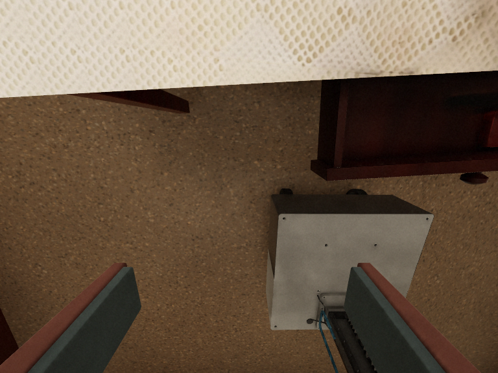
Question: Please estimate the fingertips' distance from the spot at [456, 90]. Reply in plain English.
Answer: It's 35.1 cm.

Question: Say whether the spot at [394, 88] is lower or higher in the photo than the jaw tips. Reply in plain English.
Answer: In the photo, the spot at [394, 88] appears higher than the jaw tips.

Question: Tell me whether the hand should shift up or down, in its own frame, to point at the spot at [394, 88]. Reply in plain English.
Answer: Move the gripper up.

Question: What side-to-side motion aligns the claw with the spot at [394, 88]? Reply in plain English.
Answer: Something like 18.8 cm right.

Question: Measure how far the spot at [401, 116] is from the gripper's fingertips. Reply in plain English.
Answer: Approximately 29.5 cm.

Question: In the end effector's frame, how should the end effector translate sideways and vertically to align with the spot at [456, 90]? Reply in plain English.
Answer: Shift 26.9 cm right and 10.3 cm up.

